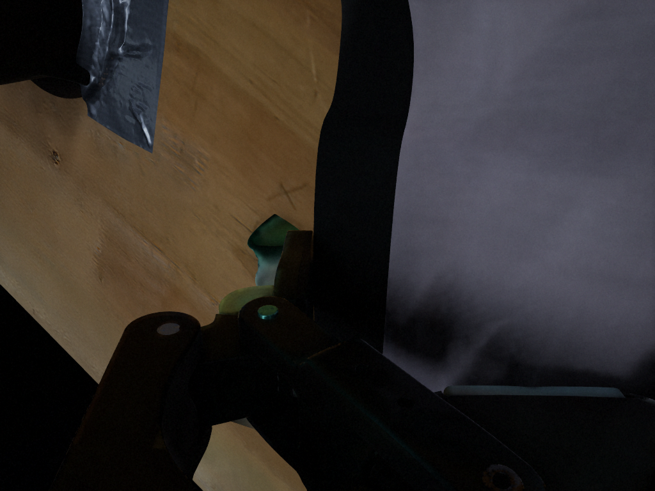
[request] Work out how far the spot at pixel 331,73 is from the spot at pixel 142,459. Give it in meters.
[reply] I'd say 0.176 m.
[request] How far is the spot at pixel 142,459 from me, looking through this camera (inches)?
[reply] It's 3.1 in away.
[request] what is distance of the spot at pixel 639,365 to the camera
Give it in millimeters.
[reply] 101 mm or so.
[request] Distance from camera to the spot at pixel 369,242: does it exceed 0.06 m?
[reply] Yes
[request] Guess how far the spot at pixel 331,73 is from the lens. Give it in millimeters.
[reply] Its depth is about 224 mm.
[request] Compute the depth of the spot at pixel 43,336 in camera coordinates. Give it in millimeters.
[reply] Approximately 733 mm.
